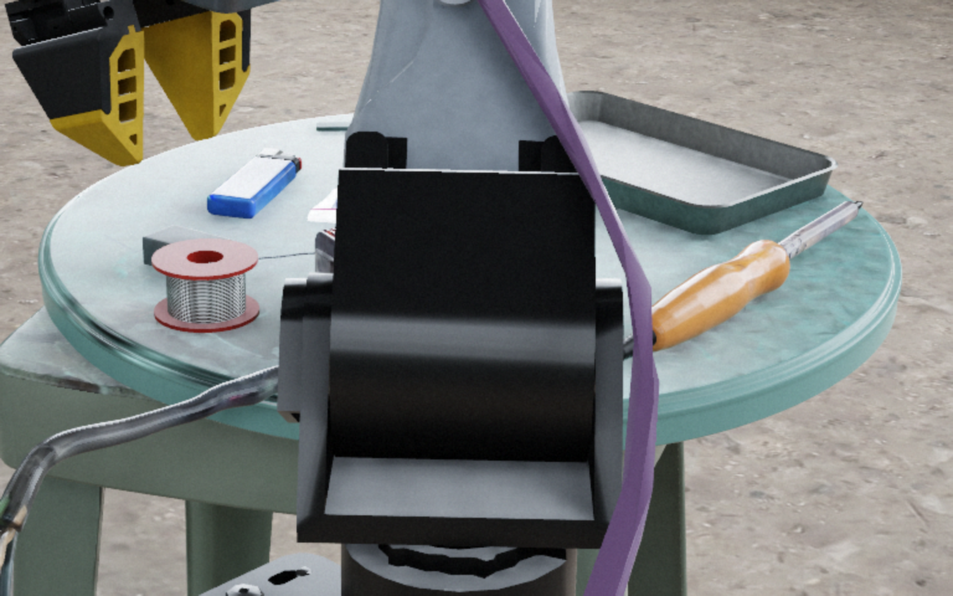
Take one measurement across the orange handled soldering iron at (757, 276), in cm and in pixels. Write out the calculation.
Actual size ≈ 2.2 cm
Opposite edges: (743, 249), (766, 292)
Size in the image = √((766 − 743)² + (292 − 249)²) = 49 px
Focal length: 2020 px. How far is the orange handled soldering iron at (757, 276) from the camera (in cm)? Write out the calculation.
Depth = focal length × actual size ÷ size in the image = 2020 × 2.2 ÷ 49 = 90.7 cm
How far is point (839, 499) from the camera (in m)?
1.73
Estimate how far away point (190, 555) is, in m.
1.20
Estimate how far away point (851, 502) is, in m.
1.73
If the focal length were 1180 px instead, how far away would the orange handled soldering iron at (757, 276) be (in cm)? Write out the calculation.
Depth = focal length × actual size ÷ size in the image = 1180 × 2.2 ÷ 49 = 53.0 cm
